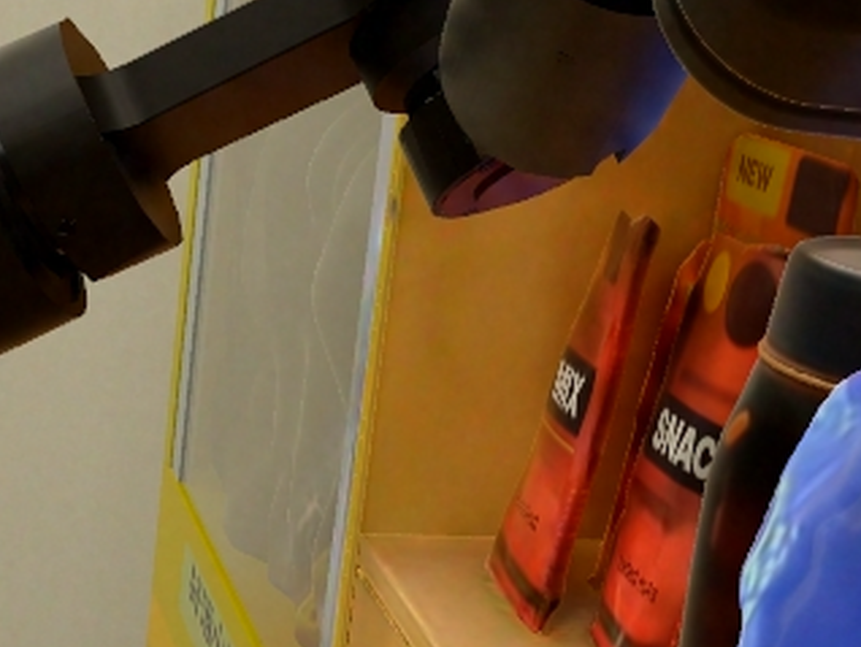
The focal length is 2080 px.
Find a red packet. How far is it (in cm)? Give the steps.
Pixel: (553, 512)
Edges: (514, 613), (626, 214)
Size in pixels = √((626 − 514)² + (613 − 214)²) = 414 px
True size ≈ 18.8 cm
Distance from the camera = focal length × true size ÷ size in pixels = 2080 × 18.8 ÷ 414 = 94.5 cm
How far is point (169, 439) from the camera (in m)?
1.57
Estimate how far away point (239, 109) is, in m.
0.42
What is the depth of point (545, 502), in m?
0.92
